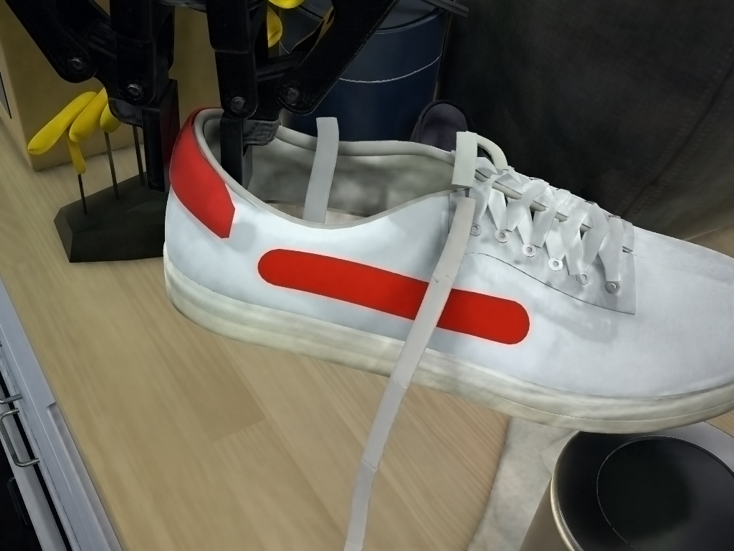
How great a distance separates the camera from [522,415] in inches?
11.22

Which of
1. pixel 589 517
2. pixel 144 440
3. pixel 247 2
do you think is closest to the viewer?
pixel 247 2

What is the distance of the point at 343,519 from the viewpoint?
0.465 metres

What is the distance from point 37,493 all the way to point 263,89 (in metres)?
1.057

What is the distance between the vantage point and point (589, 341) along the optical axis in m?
0.276

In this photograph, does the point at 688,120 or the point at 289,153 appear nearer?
the point at 289,153

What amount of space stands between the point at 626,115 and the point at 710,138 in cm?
6.1

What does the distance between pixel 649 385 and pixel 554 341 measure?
0.036 metres

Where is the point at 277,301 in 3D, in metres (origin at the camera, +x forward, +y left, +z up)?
(0.286, 0.032, -0.009)

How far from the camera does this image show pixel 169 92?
27.8cm

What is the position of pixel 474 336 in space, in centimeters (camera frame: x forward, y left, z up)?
(27.6, -3.8, -2.1)

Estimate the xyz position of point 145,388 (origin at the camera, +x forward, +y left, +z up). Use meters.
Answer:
(0.524, 0.147, -0.075)

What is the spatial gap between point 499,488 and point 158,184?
30.1 centimetres

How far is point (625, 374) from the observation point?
10.80 inches

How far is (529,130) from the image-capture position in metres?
0.650

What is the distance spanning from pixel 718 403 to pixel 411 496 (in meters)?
0.239

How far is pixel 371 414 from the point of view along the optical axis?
0.523m

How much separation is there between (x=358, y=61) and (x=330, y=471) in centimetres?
32.7

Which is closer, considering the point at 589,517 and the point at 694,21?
the point at 589,517

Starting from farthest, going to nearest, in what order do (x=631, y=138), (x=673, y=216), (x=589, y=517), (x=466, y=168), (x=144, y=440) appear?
(x=673, y=216)
(x=631, y=138)
(x=144, y=440)
(x=589, y=517)
(x=466, y=168)

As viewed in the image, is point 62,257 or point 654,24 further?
point 62,257

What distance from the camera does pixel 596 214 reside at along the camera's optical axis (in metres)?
0.298

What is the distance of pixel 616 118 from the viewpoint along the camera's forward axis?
1.893 ft
